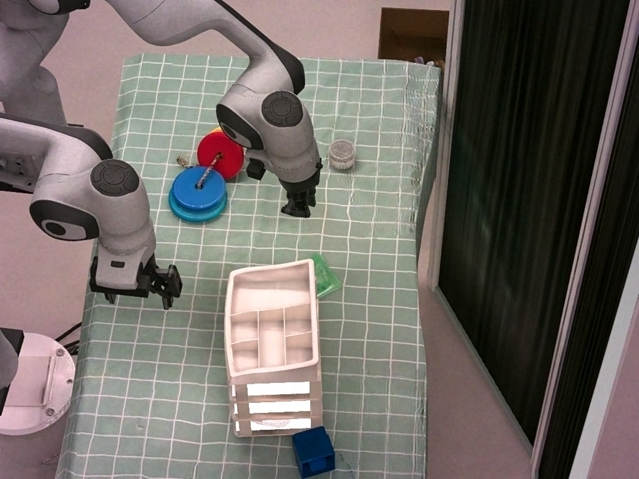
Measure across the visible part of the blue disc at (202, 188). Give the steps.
Actual size ~ 10.7 cm
Edge pixels: (171, 188), (225, 188)
Size in the image = 225 - 171 = 54 px
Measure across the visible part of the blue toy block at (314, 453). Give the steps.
Actual size ~ 8.5 cm
Edge pixels: (307, 429), (320, 473)
Size in the image = sqrt((320 - 307)**2 + (473 - 429)**2) = 46 px
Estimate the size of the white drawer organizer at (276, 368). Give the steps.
Actual size ~ 31.2 cm
Edge pixels: (268, 265), (276, 435)
Size in the image = sqrt((276 - 268)**2 + (435 - 265)**2) = 170 px
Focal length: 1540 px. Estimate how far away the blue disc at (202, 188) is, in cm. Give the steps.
Distance from the camera = focal length * actual size / size in the image = 1540 * 10.7 / 54 = 305.1 cm
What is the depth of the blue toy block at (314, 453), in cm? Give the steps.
Distance from the camera = focal length * actual size / size in the image = 1540 * 8.5 / 46 = 284.6 cm
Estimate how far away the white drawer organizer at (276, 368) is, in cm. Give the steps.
Distance from the camera = focal length * actual size / size in the image = 1540 * 31.2 / 170 = 282.6 cm
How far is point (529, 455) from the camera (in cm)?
352.1
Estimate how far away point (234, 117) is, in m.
2.629
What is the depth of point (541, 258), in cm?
305.3
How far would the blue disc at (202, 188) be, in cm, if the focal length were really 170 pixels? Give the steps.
Distance from the camera = focal length * actual size / size in the image = 170 * 10.7 / 54 = 33.7 cm
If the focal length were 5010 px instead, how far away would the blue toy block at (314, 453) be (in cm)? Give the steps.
Distance from the camera = focal length * actual size / size in the image = 5010 * 8.5 / 46 = 925.8 cm
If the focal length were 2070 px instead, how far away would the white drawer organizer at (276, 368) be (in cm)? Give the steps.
Distance from the camera = focal length * actual size / size in the image = 2070 * 31.2 / 170 = 379.9 cm
